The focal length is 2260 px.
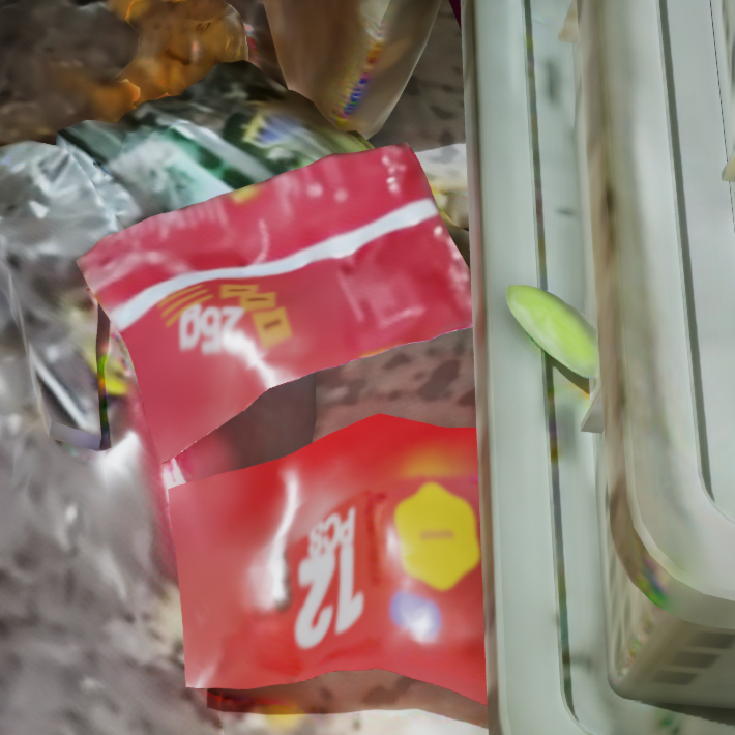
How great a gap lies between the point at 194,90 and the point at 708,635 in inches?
17.39

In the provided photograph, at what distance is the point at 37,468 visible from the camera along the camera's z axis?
38.44 inches

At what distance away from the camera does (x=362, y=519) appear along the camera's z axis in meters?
0.94

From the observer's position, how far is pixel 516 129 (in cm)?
94.6

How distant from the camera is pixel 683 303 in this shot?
71.4cm

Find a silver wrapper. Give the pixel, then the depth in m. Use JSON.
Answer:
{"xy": [22, 213], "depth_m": 1.025}

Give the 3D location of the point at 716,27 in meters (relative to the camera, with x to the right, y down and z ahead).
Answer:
(0.122, -0.119, 0.788)

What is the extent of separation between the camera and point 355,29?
1.03 meters

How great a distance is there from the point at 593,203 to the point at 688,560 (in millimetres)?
141

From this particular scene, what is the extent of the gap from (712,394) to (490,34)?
0.31 metres

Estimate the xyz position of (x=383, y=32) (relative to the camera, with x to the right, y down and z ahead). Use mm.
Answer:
(7, -151, 1022)

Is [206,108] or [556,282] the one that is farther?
[206,108]

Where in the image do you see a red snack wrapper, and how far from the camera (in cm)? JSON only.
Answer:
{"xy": [300, 297], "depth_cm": 96.1}

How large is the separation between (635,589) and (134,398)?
0.959 feet

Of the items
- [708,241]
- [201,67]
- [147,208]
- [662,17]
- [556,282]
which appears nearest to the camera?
[708,241]

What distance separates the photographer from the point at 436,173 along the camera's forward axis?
3.619 ft

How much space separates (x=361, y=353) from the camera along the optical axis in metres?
0.94

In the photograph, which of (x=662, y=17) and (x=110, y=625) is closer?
(x=662, y=17)

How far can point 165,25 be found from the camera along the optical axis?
3.673 feet
